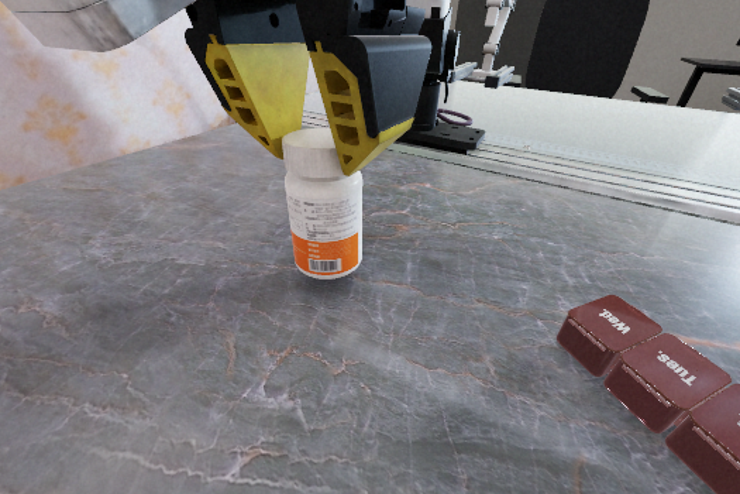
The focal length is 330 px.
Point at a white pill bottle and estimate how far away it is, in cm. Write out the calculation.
Location: (319, 229)
Edges: (290, 225), (361, 225)
Size in pixels = 361 − 290 = 71 px
True size ≈ 4.1 cm
Depth = focal length × true size ÷ size in pixels = 330 × 4.1 ÷ 71 = 19.1 cm
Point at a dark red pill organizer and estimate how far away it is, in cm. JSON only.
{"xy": [715, 434], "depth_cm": 12.3}
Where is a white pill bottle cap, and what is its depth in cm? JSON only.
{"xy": [315, 146], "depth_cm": 16.3}
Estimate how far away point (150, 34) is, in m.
0.43
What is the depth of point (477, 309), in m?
0.20
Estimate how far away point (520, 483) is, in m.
0.13
